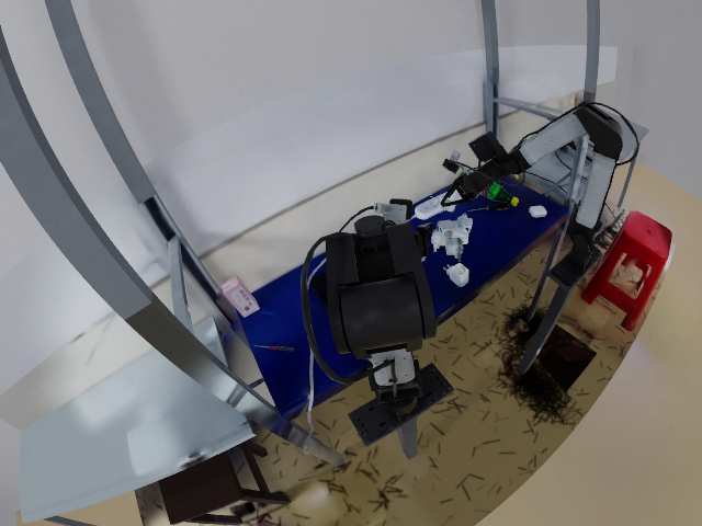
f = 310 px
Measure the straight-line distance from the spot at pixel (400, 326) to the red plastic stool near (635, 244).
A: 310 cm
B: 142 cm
B
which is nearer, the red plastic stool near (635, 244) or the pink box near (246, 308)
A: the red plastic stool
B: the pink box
B
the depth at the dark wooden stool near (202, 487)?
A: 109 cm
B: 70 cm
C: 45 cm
B
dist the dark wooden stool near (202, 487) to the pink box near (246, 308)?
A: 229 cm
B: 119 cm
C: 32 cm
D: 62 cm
D
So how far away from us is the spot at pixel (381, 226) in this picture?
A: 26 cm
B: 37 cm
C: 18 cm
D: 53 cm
D
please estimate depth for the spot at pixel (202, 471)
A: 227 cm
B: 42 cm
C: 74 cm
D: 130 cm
C
